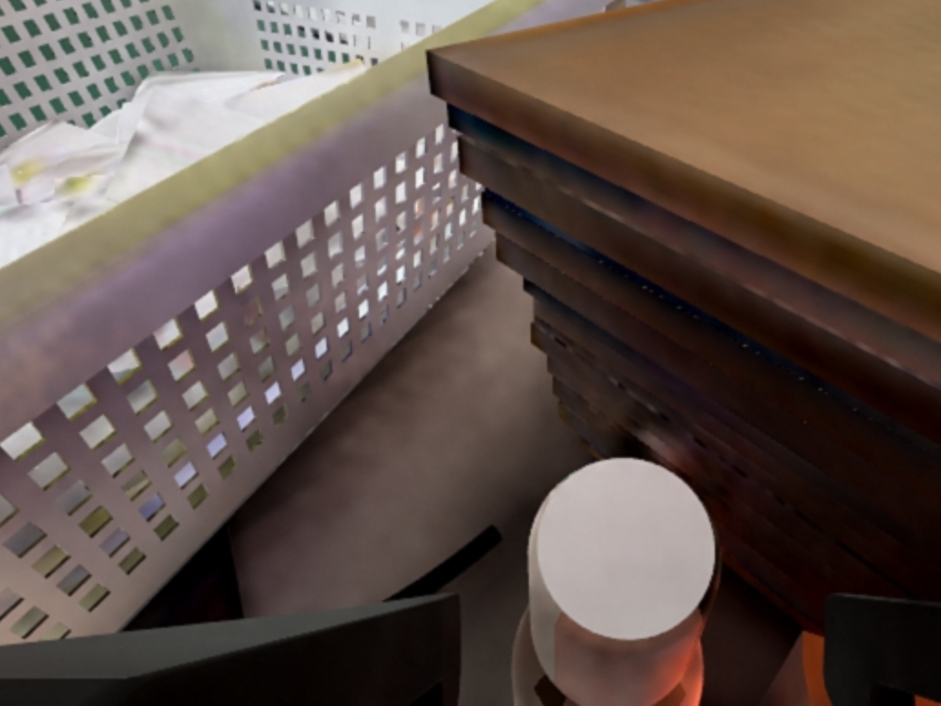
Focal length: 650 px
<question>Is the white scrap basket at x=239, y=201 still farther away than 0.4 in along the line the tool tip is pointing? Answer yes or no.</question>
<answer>Yes</answer>
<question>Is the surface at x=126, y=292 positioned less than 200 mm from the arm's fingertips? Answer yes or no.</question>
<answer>Yes</answer>
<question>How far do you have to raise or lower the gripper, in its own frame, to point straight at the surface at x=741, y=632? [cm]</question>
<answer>Down 3.5 cm</answer>
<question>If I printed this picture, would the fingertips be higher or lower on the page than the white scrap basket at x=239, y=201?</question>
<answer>Lower</answer>
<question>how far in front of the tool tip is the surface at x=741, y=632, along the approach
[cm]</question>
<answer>~7.1 cm</answer>
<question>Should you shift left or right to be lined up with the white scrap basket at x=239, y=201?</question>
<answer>Left</answer>
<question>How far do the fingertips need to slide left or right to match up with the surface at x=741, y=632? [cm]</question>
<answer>Right 3.6 cm</answer>
